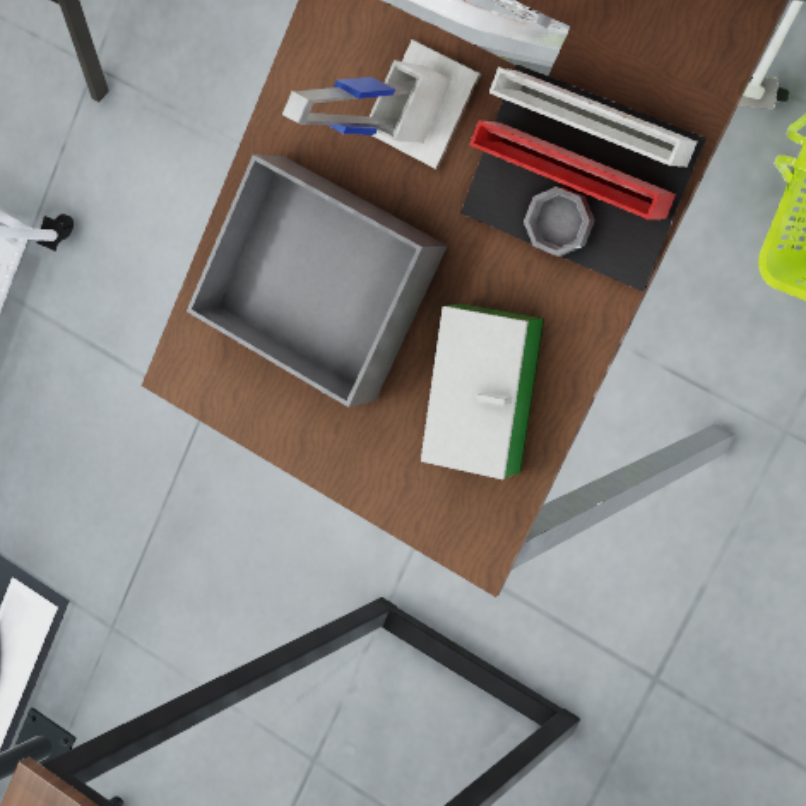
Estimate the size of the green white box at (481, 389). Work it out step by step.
True size ≈ 14.0 cm
Opposite edges: (469, 472), (493, 310)
Size in the image = √((493 − 469)² + (472 − 310)²) = 164 px
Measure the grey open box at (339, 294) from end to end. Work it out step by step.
True size ≈ 19.1 cm
Opposite edges: (220, 229), (406, 330)
Size in the image = √((406 − 220)² + (330 − 229)²) = 212 px
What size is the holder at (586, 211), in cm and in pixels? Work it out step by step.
True size ≈ 18.0 cm
Opposite edges: (474, 133), (675, 215)
Size in the image = √((675 − 474)² + (215 − 133)²) = 217 px
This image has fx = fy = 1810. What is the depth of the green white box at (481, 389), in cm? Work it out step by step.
Depth = focal length × true size ÷ size in the image = 1810 × 14.0 ÷ 164 = 154.5 cm
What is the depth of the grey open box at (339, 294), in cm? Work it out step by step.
Depth = focal length × true size ÷ size in the image = 1810 × 19.1 ÷ 212 = 163.1 cm
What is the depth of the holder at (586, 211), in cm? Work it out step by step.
Depth = focal length × true size ÷ size in the image = 1810 × 18.0 ÷ 217 = 150.1 cm
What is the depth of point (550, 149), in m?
1.476
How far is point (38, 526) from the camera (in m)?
2.887
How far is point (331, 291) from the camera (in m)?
1.627
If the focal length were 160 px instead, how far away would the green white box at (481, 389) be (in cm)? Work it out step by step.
Depth = focal length × true size ÷ size in the image = 160 × 14.0 ÷ 164 = 13.7 cm
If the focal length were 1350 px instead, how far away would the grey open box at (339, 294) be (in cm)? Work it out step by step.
Depth = focal length × true size ÷ size in the image = 1350 × 19.1 ÷ 212 = 121.6 cm
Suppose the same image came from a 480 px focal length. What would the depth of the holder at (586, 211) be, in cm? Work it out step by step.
Depth = focal length × true size ÷ size in the image = 480 × 18.0 ÷ 217 = 39.8 cm
